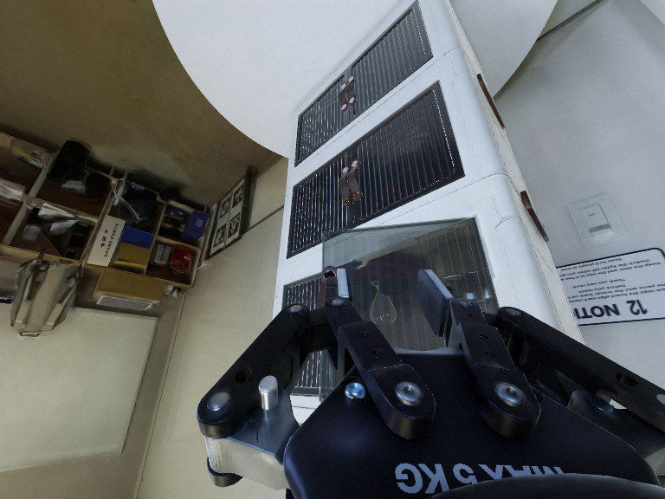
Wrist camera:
Can you tell how far pixel (294, 403) is from the camera?
=> About 0.442 meters from the camera.
Distance from pixel (347, 180) to pixel (627, 145)?
=> It comes to 0.623 meters.
depth from camera for pixel (347, 180)
=> Roughly 0.511 meters.
